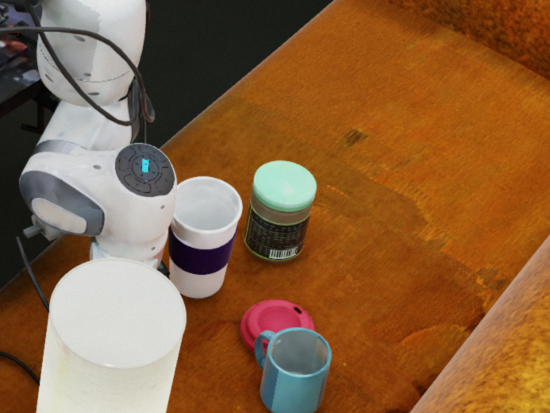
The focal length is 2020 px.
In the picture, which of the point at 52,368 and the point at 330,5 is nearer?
the point at 52,368

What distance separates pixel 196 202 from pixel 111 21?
1.872 feet

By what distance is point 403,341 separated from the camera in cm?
261.5

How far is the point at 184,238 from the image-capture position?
251.5 centimetres

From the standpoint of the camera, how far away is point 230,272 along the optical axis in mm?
2652

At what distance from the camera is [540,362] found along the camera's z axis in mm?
2051

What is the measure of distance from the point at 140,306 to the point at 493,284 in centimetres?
68.1

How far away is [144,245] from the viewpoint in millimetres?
2336

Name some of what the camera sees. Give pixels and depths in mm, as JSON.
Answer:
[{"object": "container", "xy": [264, 228], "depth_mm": 2634}, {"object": "blue mug", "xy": [290, 374], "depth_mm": 2427}]

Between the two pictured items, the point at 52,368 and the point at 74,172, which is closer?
the point at 52,368

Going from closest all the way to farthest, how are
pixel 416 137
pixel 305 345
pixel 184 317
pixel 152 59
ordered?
1. pixel 184 317
2. pixel 305 345
3. pixel 416 137
4. pixel 152 59

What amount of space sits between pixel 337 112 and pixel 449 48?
0.767ft

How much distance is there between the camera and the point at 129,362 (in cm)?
227.3

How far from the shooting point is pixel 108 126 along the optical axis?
2.338m

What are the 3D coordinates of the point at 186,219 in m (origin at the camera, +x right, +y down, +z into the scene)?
(-0.114, 0.017, 2.587)

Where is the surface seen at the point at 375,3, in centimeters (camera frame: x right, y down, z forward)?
(15.3, -31.0, 308.7)

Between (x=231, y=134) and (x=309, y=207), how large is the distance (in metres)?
0.275

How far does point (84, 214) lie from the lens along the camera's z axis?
2.289 meters
